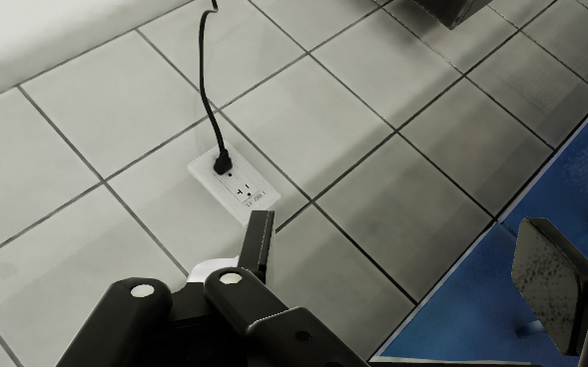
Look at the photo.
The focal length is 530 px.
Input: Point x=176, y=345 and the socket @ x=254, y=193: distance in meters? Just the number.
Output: 0.624
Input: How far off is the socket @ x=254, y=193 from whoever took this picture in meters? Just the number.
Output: 0.734
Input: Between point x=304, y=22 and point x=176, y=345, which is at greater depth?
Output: point x=304, y=22
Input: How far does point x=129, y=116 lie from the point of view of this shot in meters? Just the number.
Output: 0.762
